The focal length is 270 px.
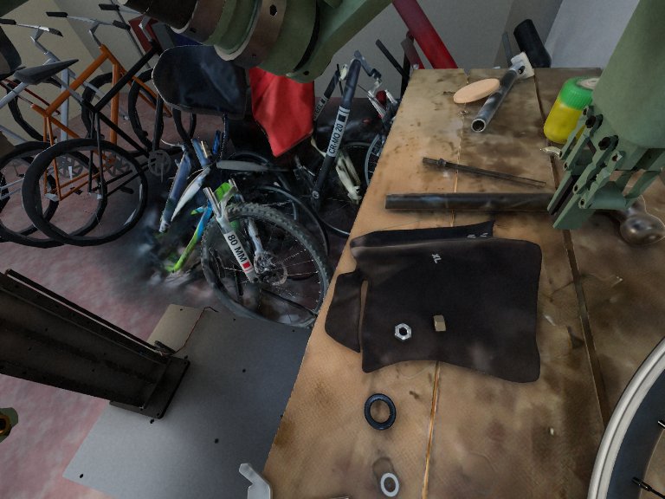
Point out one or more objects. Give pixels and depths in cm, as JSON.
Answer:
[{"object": "dark axle", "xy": [443, 163], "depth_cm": 46.7}, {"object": "tan disc", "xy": [489, 85], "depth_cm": 57.6}, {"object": "grey seatpost", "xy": [522, 68], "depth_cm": 60.9}, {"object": "hammer", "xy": [500, 199], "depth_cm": 38.5}, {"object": "dark brown sheet", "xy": [460, 259], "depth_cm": 34.8}]

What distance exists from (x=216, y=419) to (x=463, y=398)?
2.570 feet

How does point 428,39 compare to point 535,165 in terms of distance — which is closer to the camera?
point 535,165

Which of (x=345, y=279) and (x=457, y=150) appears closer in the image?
(x=345, y=279)

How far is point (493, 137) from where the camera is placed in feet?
1.705

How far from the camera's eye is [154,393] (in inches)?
33.09

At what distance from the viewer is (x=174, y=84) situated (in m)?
0.842

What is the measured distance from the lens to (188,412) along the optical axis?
0.810 metres

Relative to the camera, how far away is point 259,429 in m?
0.763

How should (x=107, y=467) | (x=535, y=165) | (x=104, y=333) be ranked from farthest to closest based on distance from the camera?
(x=107, y=467)
(x=104, y=333)
(x=535, y=165)

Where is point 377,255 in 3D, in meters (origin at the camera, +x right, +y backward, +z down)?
(0.061, -0.371, 0.009)

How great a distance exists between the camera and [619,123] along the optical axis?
20.3 centimetres

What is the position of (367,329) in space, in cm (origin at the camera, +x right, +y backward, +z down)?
(4.0, -31.0, 9.1)

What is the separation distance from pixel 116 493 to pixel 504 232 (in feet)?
3.583

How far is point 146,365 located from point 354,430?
83.3 cm

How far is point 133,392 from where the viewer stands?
79.1 cm

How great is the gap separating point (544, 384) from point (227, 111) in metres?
1.058

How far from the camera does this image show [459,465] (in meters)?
0.234
